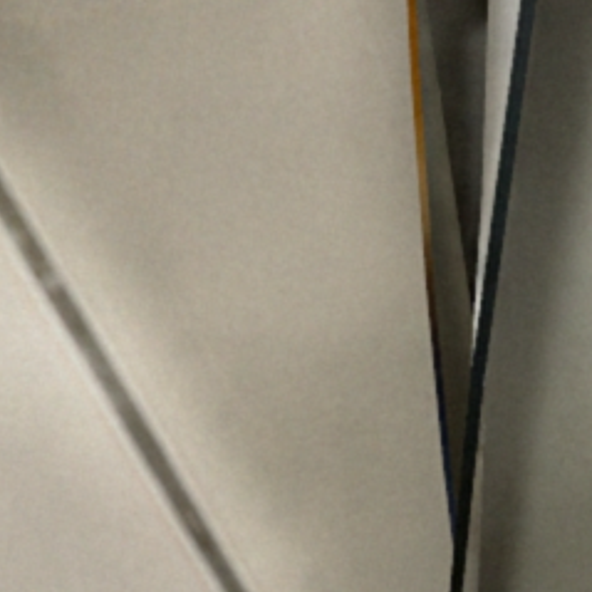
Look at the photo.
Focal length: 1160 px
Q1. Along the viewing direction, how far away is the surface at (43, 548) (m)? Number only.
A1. 0.192

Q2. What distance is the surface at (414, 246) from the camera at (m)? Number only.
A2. 0.167

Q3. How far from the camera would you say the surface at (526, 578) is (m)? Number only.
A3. 0.099

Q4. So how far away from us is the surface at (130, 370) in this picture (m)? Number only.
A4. 0.178

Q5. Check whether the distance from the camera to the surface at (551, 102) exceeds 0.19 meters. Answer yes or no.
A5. no

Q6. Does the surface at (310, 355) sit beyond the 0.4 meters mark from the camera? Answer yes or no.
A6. no

